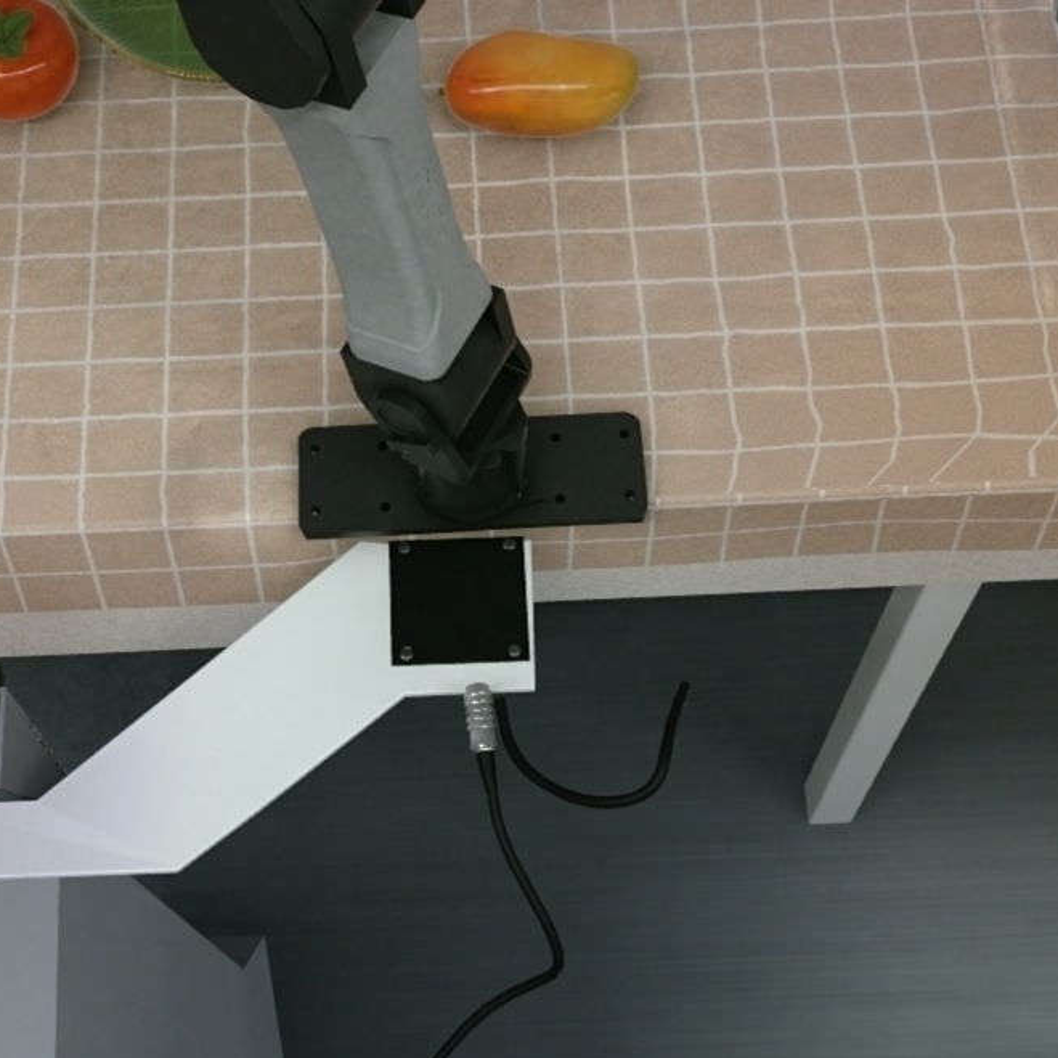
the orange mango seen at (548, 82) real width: 6.3cm
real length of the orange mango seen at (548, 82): 11.4cm
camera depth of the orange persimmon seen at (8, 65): 116.8cm
